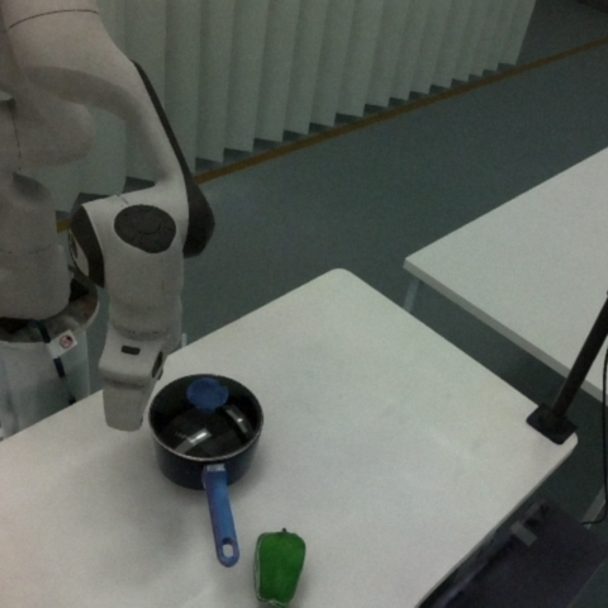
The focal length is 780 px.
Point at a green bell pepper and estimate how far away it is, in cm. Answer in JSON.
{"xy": [271, 570], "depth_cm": 103.6}
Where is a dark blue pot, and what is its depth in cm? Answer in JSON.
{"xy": [175, 469], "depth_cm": 115.1}
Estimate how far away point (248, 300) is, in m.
2.70
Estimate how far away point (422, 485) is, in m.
1.26
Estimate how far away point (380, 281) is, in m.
2.90
